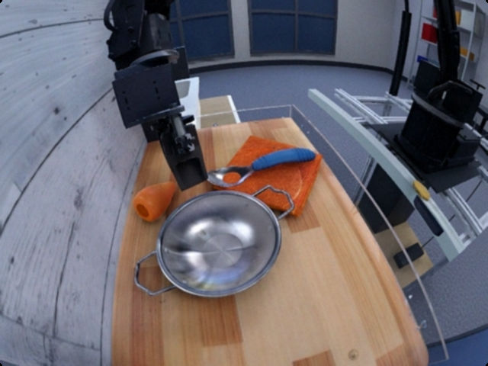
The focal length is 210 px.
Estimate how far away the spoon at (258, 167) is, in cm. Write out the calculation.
True size: about 12.5 cm
Opposite edges: (209, 182), (313, 151)
Apparent size = sqrt((313 - 209)^2 + (182 - 151)^2) = 109 px
Depth = focal length * true size / apparent size = 210 * 12.5 / 109 = 24.1 cm
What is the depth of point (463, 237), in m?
0.16
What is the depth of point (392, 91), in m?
0.47
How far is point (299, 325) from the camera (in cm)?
12.4
